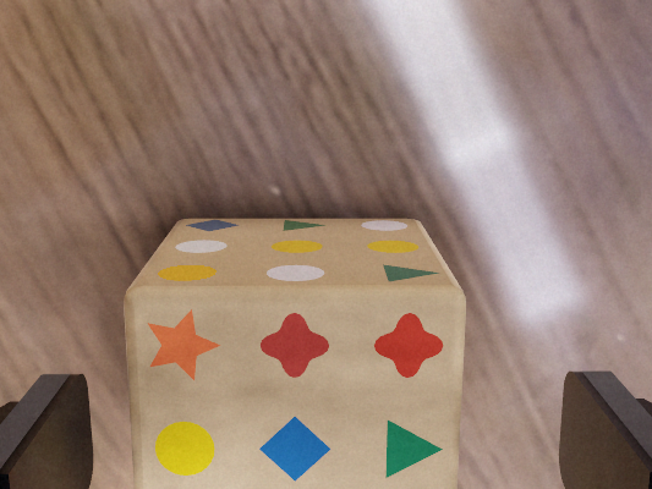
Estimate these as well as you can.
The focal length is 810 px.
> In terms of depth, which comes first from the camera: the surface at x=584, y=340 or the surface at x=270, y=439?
The surface at x=270, y=439
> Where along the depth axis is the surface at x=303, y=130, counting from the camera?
Approx. 18.4 cm
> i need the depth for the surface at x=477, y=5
Approx. 17.8 cm
